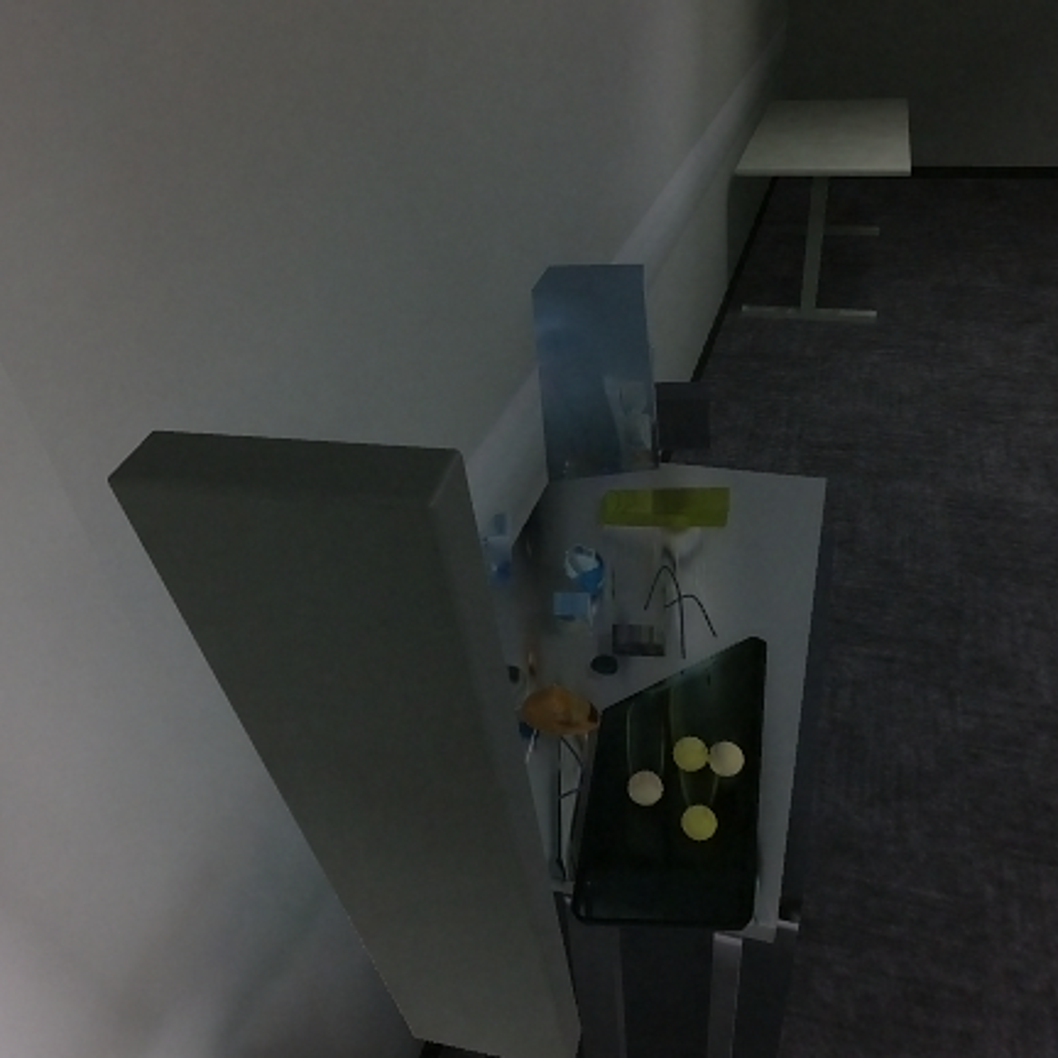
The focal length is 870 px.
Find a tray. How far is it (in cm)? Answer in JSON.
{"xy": [728, 701], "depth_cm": 139.5}
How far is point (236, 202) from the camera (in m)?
0.862
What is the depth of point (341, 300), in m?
1.064
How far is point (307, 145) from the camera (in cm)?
96.1
